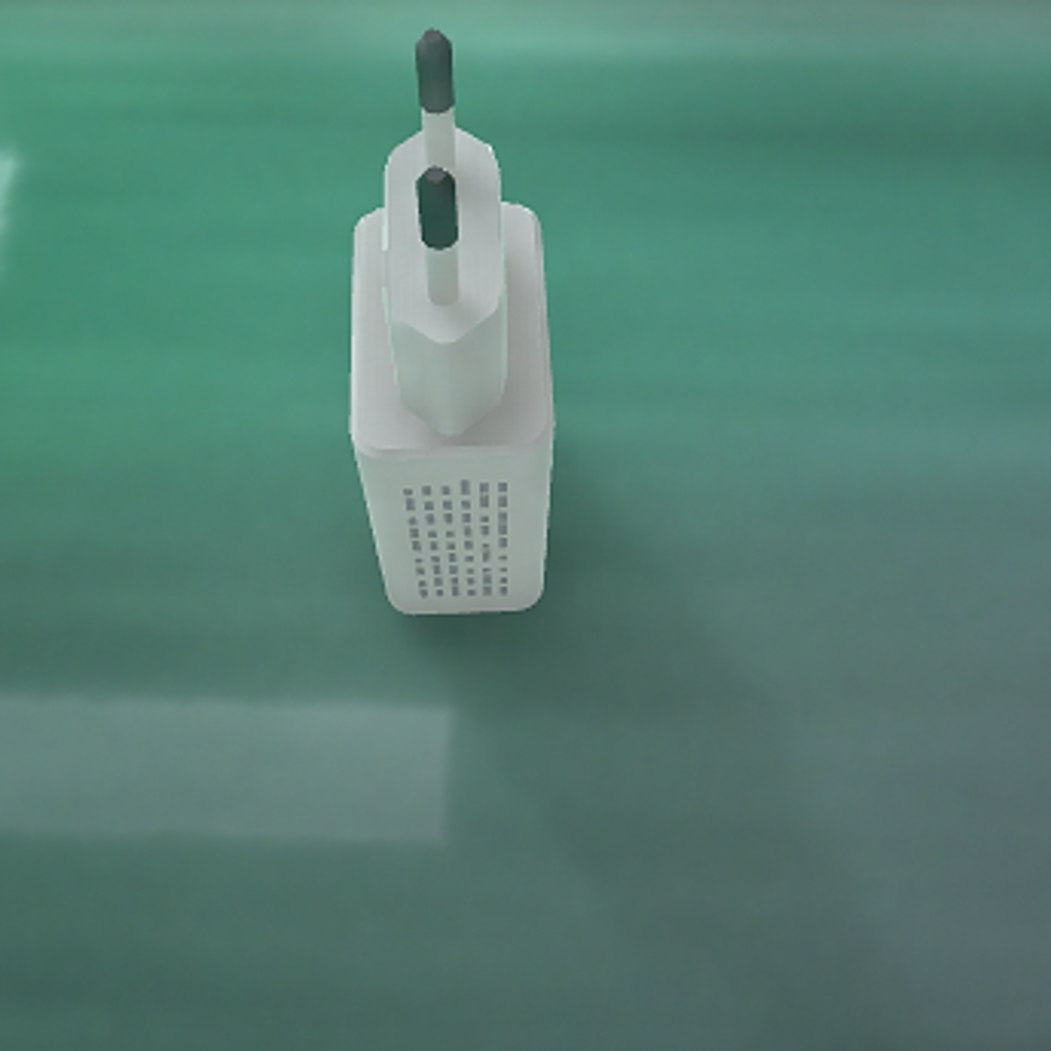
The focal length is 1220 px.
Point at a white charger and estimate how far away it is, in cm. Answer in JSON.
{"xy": [444, 288], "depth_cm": 13.0}
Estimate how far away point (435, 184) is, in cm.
11.7
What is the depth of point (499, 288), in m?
0.134
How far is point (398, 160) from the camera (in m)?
0.143
